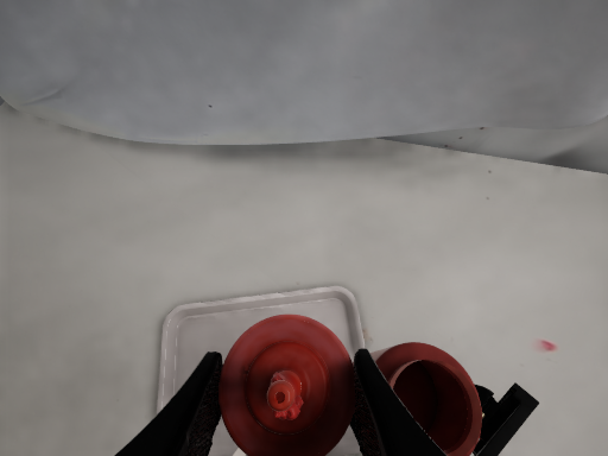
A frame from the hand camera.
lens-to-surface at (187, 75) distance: 40.9 centimeters
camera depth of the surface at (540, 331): 41.1 centimeters
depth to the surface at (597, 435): 36.2 centimeters
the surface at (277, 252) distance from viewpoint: 46.7 centimeters
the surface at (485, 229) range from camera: 47.5 centimeters
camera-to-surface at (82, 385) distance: 39.7 centimeters
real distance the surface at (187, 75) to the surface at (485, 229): 47.8 centimeters
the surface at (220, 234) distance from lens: 48.2 centimeters
